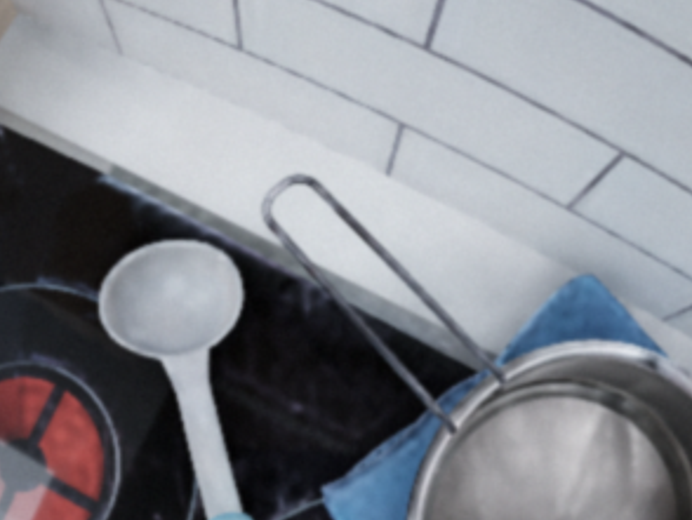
Depth comparison between the surface at (10, 462) and the surface at (220, 212): which is farther?
surface at (220, 212)
I'd like to know which is nearer the camera: the silver pot at pixel (646, 511) or the surface at (582, 83).
surface at (582, 83)
How far apart are the surface at (220, 212) and the surface at (88, 492) in real space, point to point? [millimetres]
91
What's the range from the camera to the surface at (309, 307)? [millimetres]
213
please estimate depth for the surface at (88, 492)
[millimetres]
193
Need depth of the surface at (12, 403) from the camera. [millimetres]
199
I'd like the distance from the camera to the surface at (610, 255). [millimetres]
203
Please give distance of the surface at (582, 83) from the silver pot at pixel (646, 511). [millimetres]
126
